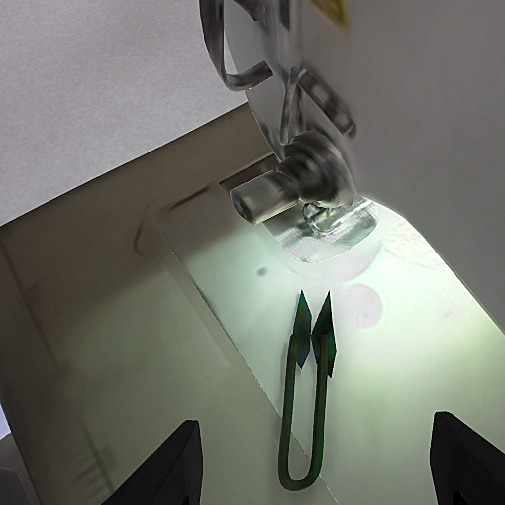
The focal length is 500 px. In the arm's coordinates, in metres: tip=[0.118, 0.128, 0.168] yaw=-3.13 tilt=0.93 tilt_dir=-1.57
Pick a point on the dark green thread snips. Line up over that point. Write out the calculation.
Dark green thread snips: at (322, 329)
Where the gripper would land: (301, 485)
Error right in the picture ≈ 0.013 m
Error up in the picture ≈ 0.073 m
Picture right, in the arm's axes = (cos(yaw), sin(yaw)) = (cos(-3.13), sin(-3.13)) = (-1.000, -0.012)
Picture up, in the arm's axes = (-sin(yaw), cos(yaw)) = (0.012, -1.000)
Move = error right × picture right + error up × picture up = 0.013 × (-1.000, -0.012) + 0.073 × (0.012, -1.000) = (-0.012, -0.073) m
Target = tip + move = (0.118, 0.128) + (-0.012, -0.073) = (0.106, 0.055) m
Length of the move = √((-0.012)² + (-0.073)²) = 0.074 m
Lined up already (within 0.02 m)? 0.074 ≥ 0.02, so no
